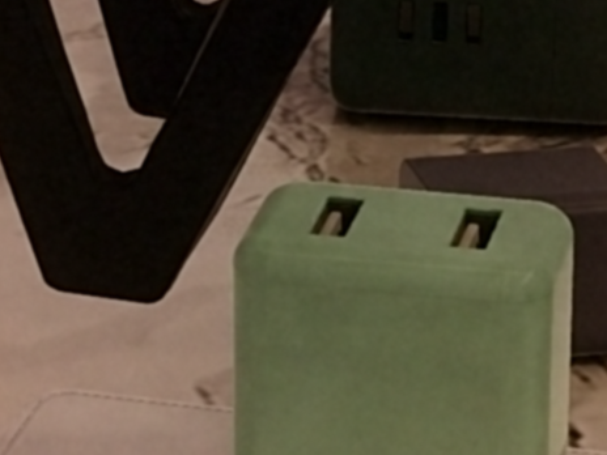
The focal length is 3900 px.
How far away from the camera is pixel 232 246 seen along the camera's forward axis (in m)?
0.688

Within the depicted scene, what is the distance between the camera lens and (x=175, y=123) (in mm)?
441

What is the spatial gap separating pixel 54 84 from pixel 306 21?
0.031 meters

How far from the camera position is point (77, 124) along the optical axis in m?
0.445

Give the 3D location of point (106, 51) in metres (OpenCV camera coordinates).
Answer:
(-0.039, -0.035, 0.782)

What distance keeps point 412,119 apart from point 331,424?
0.852ft

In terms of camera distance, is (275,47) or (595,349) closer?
(275,47)

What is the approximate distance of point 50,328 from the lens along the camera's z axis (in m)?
0.653

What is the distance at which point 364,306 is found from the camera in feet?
1.598

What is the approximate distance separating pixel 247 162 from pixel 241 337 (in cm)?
23.4

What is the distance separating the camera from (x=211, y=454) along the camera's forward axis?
53.8 centimetres

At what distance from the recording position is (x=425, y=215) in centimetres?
49.8

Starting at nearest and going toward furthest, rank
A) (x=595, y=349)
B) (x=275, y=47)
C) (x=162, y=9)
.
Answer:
(x=275, y=47) < (x=162, y=9) < (x=595, y=349)

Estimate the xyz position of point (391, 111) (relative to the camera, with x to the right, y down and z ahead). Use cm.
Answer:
(1.7, -2.2, 74.6)

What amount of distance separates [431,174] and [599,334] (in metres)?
0.038

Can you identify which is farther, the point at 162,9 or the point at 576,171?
the point at 576,171

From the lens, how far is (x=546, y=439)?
1.619 feet
